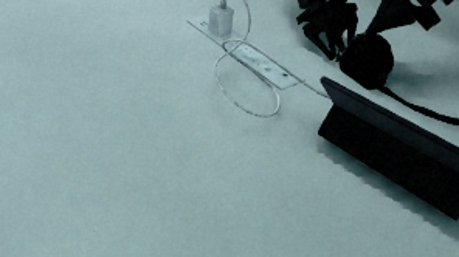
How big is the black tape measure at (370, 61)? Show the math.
Real size ≈ 9.3 cm
Endpoints: (349, 40), (387, 78)
Size in pixels = √((387 − 349)² + (78 − 40)²) = 54 px
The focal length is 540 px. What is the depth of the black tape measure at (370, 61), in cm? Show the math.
Depth = focal length × real size / size in pixels = 540 × 9.3 / 54 = 93.0 cm
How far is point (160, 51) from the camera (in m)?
1.00
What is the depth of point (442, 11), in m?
1.21
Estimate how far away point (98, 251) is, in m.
0.62
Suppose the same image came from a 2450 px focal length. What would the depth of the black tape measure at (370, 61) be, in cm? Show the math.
Depth = focal length × real size / size in pixels = 2450 × 9.3 / 54 = 421.9 cm
